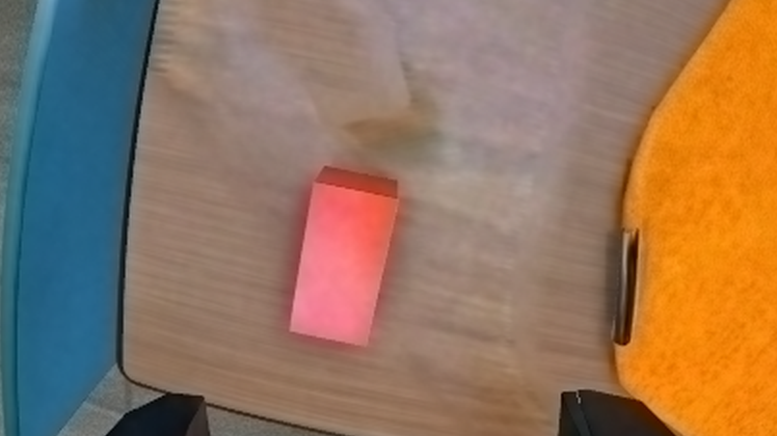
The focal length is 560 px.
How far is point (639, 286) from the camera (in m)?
0.224
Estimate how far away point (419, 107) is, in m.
0.208
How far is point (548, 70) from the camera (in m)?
0.204
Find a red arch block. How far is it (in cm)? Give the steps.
Position in the image: (351, 236)
Edges: (326, 339), (359, 173)
Size in the image = sqrt((359 - 326)**2 + (339 - 173)**2) = 169 px
True size ~ 6.2 cm
Depth = focal length * true size / size in the image = 560 * 6.2 / 169 = 20.5 cm
